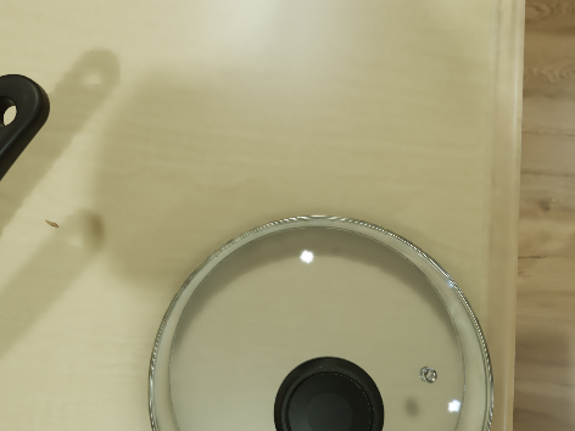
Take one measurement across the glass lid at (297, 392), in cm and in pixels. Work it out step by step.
Actual size: about 20.4 cm
Endpoints: (147, 392), (493, 392)
Size in pixels = 493 - 147 = 346 px
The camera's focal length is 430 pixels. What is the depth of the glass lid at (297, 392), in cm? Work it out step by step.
Depth = focal length * actual size / size in pixels = 430 * 20.4 / 346 = 25.4 cm
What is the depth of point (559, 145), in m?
1.083
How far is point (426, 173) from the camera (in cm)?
30.2
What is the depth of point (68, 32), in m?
0.313
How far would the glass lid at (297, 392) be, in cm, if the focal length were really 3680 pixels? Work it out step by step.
Depth = focal length * actual size / size in pixels = 3680 * 20.4 / 346 = 217.0 cm
